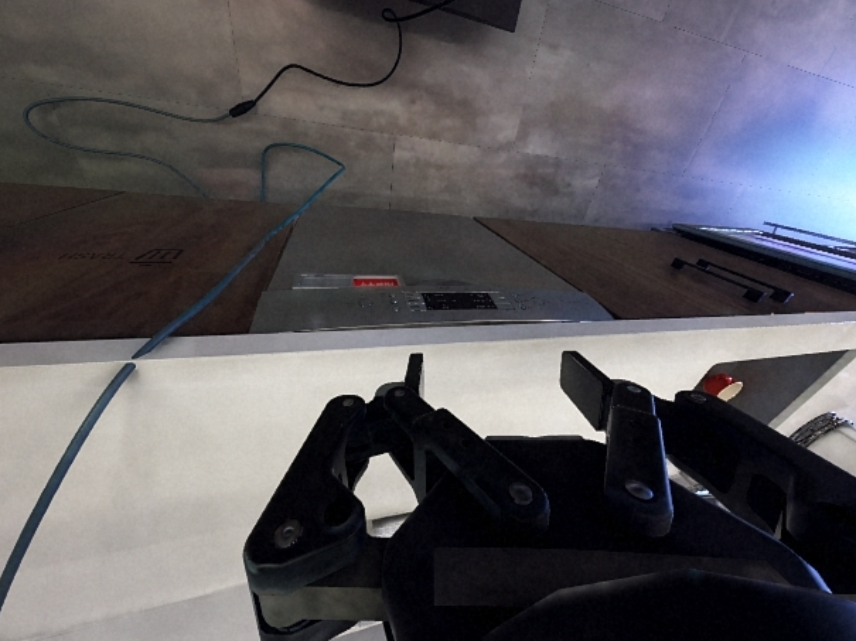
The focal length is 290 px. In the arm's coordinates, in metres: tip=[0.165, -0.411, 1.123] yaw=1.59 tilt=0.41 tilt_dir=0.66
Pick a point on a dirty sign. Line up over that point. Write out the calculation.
Dirty sign: pixel (314, 280)
Going straight down, the gripper lands at: (362, 163)
Gap right in the image ≈ -0.137 m
Gap up in the image ≈ -0.092 m
Image right, in the arm's axes = (cos(yaw), sin(yaw)) = (cos(1.59), sin(1.59)) = (-0.019, 1.000)
Image up, in the arm's axes = (-sin(yaw), cos(yaw)) = (-1.000, -0.019)
Move = gap right * image right + gap up * image up = -0.137 * (-0.019, 1.000) + (-0.092) * (-1.000, -0.019) = (0.095, -0.135) m
Goal = tip + move = (0.165, -0.411) + (0.095, -0.135) = (0.260, -0.546) m
Distance to move = sqrt(0.095^2 + (-0.135)^2) = 0.165 m
Already lined up (within 0.02 m)? 0.165 >= 0.02, so no
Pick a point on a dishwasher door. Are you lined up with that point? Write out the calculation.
Dishwasher door: pixel (471, 290)
Going straight down, the gripper lands at: (362, 163)
Gap right in the image ≈ 0.116 m
Gap up in the image ≈ -0.130 m
Image right, in the arm's axes = (cos(yaw), sin(yaw)) = (cos(1.59), sin(1.59)) = (-0.019, 1.000)
Image up, in the arm's axes = (-sin(yaw), cos(yaw)) = (-1.000, -0.019)
Move = gap right * image right + gap up * image up = 0.116 * (-0.019, 1.000) + (-0.130) * (-1.000, -0.019) = (0.128, 0.118) m
Goal = tip + move = (0.165, -0.411) + (0.128, 0.118) = (0.293, -0.293) m
Distance to move = sqrt(0.128^2 + 0.118^2) = 0.174 m
Lined up (within 0.02 m)? 0.174 >= 0.02, so no
